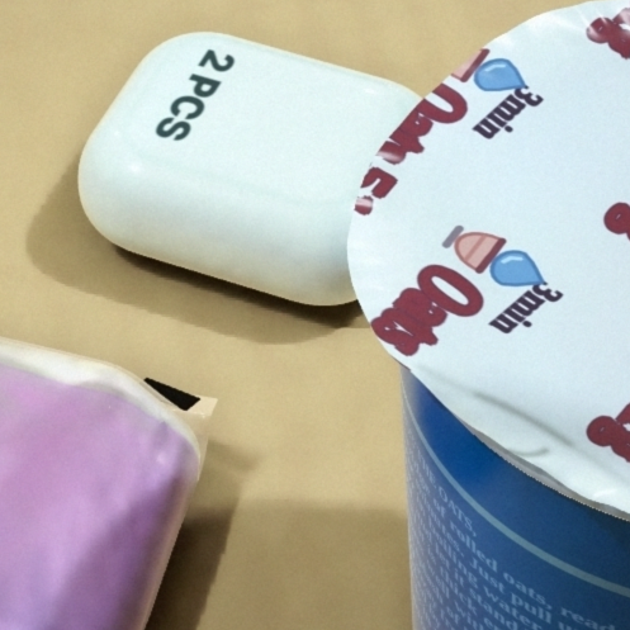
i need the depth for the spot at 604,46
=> 16.8 in
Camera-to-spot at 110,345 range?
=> 19.7 in
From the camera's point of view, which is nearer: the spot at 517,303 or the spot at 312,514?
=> The spot at 517,303
